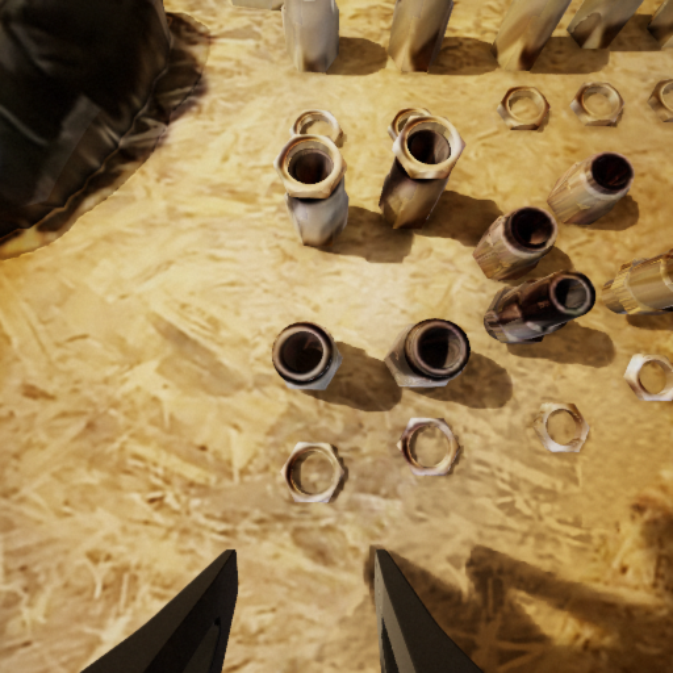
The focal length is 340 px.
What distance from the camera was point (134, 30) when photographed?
0.545ft

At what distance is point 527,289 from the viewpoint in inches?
5.28

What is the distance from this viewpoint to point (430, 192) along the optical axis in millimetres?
148

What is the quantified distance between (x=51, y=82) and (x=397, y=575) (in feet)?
0.758

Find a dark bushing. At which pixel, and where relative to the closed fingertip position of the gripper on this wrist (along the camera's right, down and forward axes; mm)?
(527, 304), offset (83, -79, 34)

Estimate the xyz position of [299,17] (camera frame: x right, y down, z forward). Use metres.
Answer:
(-0.019, -0.157, 0.168)

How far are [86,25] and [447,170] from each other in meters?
0.176

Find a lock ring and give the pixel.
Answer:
(295, 490)

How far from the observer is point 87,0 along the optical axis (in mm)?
154

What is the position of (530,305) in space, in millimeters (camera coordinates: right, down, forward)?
(74, -12, 130)

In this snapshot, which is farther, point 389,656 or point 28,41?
point 28,41

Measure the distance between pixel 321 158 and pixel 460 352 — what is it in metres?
0.096

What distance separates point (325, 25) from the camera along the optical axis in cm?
17.2

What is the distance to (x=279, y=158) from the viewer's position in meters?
0.133

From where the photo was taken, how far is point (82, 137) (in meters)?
0.163

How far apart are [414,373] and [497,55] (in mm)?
198

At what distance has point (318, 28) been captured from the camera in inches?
6.77

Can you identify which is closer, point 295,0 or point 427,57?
point 295,0

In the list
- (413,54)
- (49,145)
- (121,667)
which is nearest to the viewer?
(121,667)
